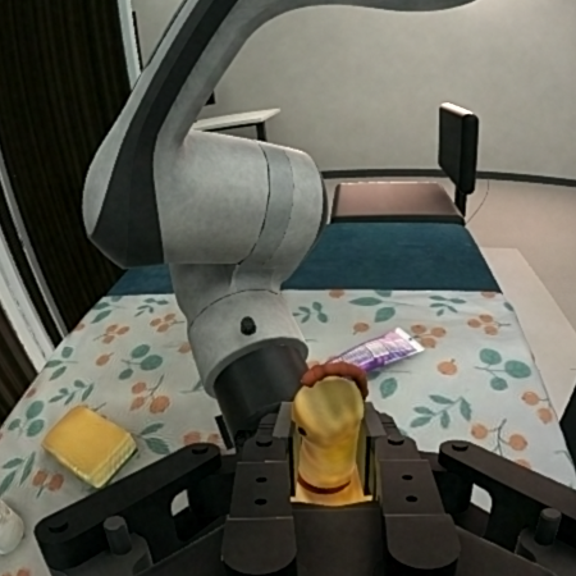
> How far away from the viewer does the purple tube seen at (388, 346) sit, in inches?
around 18.5 in
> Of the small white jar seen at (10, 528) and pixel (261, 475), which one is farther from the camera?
the small white jar seen at (10, 528)
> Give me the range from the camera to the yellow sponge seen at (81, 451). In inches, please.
around 14.6 in
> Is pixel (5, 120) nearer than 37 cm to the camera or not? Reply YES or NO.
NO
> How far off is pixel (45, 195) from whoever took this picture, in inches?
around 38.1 in
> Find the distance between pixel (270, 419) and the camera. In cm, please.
around 14.3 cm
